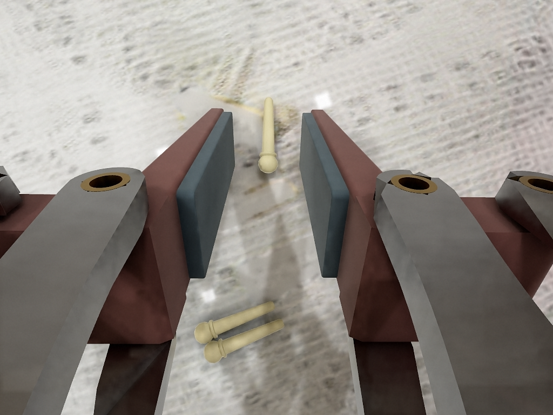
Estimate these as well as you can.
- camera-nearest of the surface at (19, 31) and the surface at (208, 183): the surface at (208, 183)
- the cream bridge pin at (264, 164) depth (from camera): 11.5 cm
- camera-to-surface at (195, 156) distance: 6.5 cm
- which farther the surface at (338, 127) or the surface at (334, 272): the surface at (338, 127)
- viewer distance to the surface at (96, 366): 11.4 cm
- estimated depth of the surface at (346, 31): 12.9 cm
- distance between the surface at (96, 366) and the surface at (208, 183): 9.5 cm
